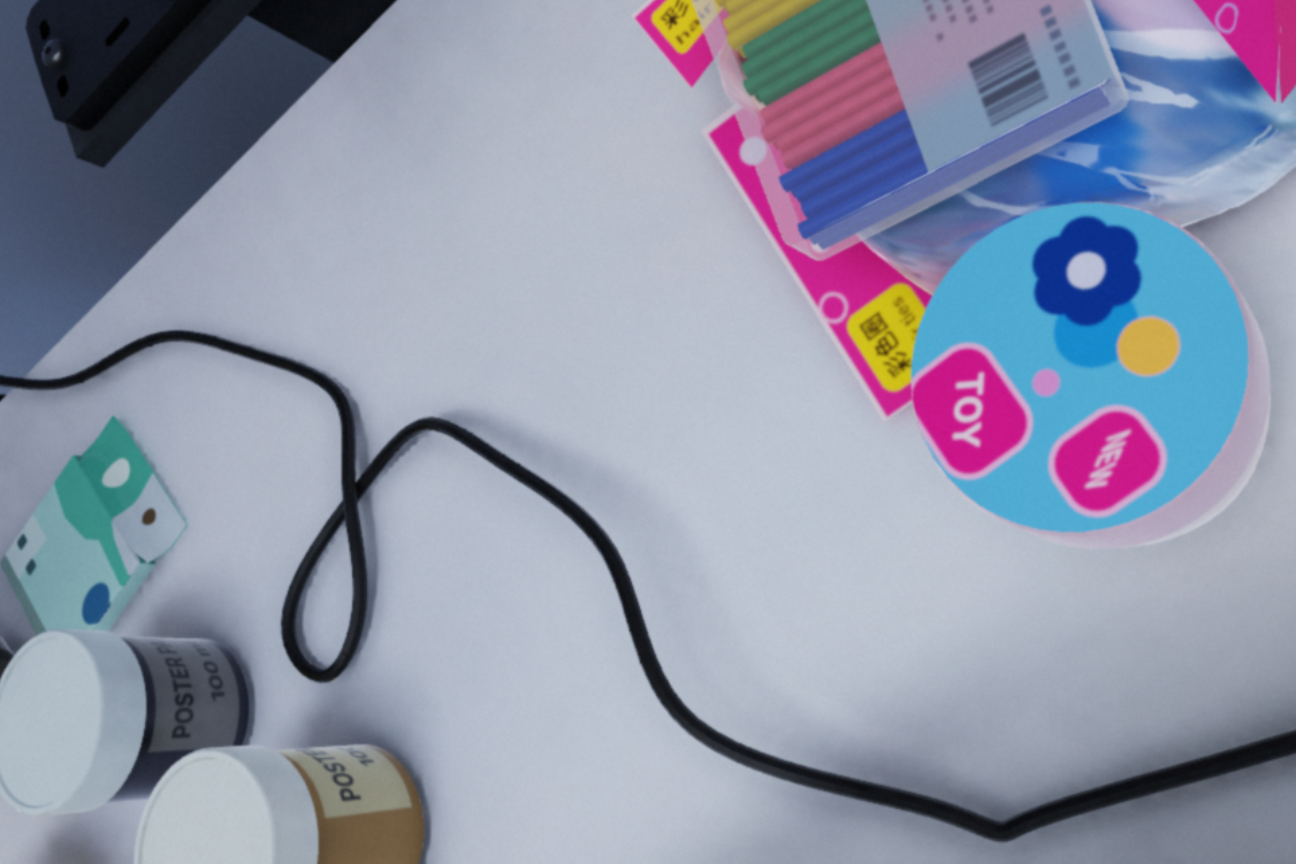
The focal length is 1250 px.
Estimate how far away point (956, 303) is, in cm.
25.2
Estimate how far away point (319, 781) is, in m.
0.344
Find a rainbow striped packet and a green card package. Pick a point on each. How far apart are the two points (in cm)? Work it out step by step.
Rainbow striped packet: at (844, 131), depth ≈ 27.1 cm
Green card package: at (114, 531), depth ≈ 45.2 cm
Difference across the image ≈ 27.3 cm
Depth difference = 45.2 - 27.1 = 18.1 cm
Total distance = sqrt(difference across the image^2 + depth difference^2) = sqrt(27.3^2 + 18.1^2) = 32.8 cm
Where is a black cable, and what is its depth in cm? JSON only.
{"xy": [1085, 802], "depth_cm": 27.7}
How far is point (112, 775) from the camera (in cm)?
37.0
